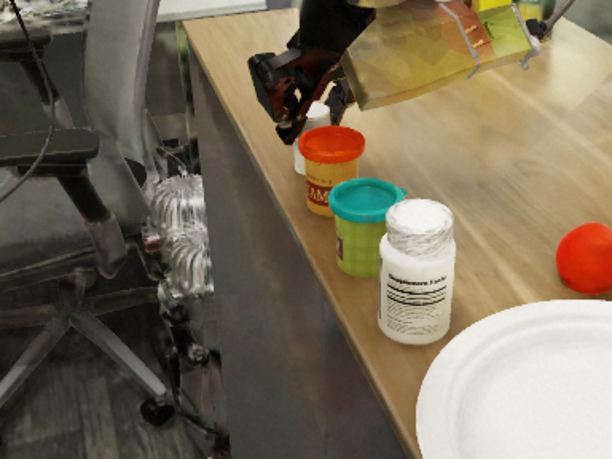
Please determine how far apart the red rounded toy @ (601, 262) and the office chair @ (34, 241) are. Tell me briefly. -> About 130.3 cm apart.
Is the red rounded toy @ (601, 262) or is the office chair @ (34, 241) the farther one from the camera? Answer in a sentence. -> It's the office chair.
What's the depth to the white pill bottle @ (427, 313)? Tell me briefly. -> Approximately 51.2 cm.
Tell me if the spot at pixel (356, 51) is beyond 83 cm from the camera. Yes or no? -> no
Do you think the spot at pixel (469, 383) or the spot at pixel (332, 260) is closer to the camera? Answer in a sentence. -> The spot at pixel (469, 383) is closer.
